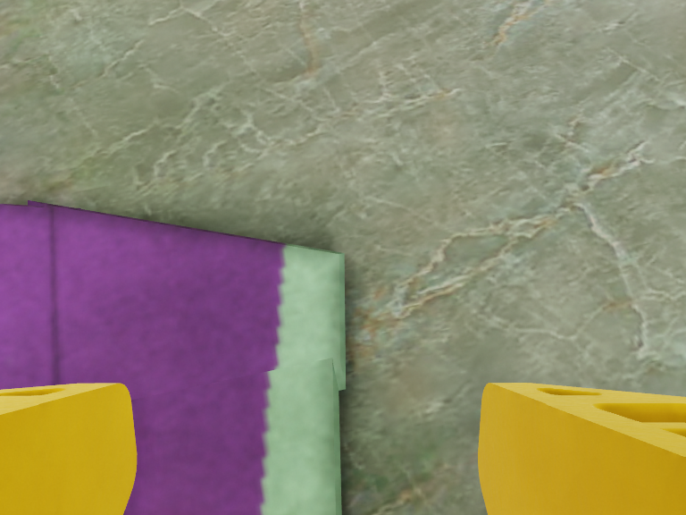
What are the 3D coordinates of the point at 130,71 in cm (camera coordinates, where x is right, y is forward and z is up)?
(-5.8, 15.9, 5.1)

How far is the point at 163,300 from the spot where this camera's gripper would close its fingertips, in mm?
65

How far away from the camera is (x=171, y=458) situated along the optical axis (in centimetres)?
12.0

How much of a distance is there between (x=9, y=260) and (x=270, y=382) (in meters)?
0.07

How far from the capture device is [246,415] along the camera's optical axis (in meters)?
0.12

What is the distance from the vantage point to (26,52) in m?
0.16

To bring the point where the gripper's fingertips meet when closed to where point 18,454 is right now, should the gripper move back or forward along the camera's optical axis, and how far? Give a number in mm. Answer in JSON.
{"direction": "back", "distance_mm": 26}

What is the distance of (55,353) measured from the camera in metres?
0.13

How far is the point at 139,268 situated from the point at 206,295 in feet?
0.06

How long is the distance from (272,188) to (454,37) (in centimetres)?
6.7

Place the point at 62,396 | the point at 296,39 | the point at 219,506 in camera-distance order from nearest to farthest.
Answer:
the point at 62,396
the point at 219,506
the point at 296,39

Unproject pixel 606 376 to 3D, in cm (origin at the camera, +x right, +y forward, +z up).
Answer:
(5.9, 13.2, -2.7)

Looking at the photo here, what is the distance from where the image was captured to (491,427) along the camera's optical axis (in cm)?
7.4

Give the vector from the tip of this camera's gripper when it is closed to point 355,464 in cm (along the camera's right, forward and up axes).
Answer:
(0.8, 4.5, -2.1)

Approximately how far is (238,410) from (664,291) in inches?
4.02

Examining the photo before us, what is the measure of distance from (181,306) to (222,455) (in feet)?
0.11

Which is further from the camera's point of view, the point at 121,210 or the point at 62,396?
the point at 121,210

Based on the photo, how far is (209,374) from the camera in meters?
0.13

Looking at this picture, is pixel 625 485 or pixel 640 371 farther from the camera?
pixel 640 371

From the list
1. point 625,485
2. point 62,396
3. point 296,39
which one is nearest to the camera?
point 625,485

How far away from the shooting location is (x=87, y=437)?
0.218ft

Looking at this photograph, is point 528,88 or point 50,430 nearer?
point 50,430

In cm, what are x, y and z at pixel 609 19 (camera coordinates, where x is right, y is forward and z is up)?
(7.5, 16.5, 6.7)

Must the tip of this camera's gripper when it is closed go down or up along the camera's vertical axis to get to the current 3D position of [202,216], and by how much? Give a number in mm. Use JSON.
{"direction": "up", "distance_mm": 33}

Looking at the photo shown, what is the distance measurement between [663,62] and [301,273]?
0.12 m

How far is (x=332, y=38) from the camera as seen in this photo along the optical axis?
0.16 metres

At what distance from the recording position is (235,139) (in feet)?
0.50
